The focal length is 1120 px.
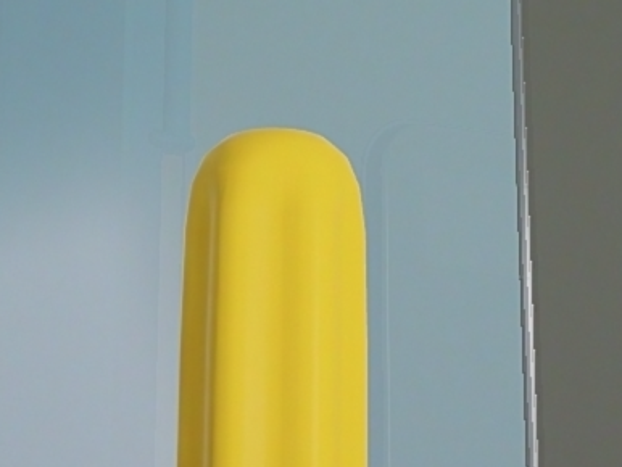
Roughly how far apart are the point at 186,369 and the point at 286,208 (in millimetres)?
19

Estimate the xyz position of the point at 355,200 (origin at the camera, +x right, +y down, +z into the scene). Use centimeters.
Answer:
(0.4, -0.3, 11.4)

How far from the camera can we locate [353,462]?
107mm

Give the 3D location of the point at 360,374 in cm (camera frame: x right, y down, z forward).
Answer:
(0.5, 1.4, 11.0)

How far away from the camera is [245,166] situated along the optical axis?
10.8 cm

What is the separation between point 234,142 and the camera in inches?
4.36

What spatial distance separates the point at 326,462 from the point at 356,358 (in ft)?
0.040

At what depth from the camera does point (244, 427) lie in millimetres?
102

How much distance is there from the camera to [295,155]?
109mm

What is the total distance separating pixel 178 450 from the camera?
0.357 feet

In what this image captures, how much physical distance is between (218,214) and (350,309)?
0.016 meters

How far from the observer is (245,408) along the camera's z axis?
0.337ft

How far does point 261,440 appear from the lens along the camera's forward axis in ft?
0.336
